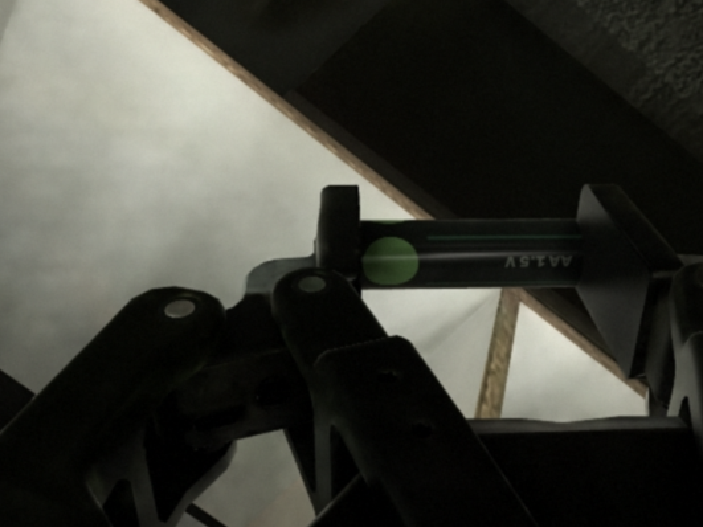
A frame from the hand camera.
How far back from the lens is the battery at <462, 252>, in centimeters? 15.3
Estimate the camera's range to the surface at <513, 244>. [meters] 0.154
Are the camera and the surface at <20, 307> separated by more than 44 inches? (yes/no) No
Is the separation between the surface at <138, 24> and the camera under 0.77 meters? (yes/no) Yes
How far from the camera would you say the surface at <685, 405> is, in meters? 0.095
